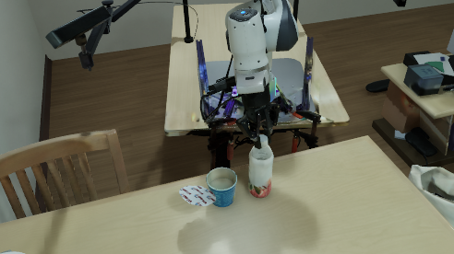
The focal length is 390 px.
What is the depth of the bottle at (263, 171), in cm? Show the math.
Physical size ≈ 6.3 cm
Opposite edges: (249, 171), (272, 171)
Size in pixels = 272 - 249 = 23 px
Depth = focal length · physical size / size in pixels = 390 · 6.3 / 23 = 106.8 cm
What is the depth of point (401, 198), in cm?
113.8
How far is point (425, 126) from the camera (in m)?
2.351
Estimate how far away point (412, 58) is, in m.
2.283
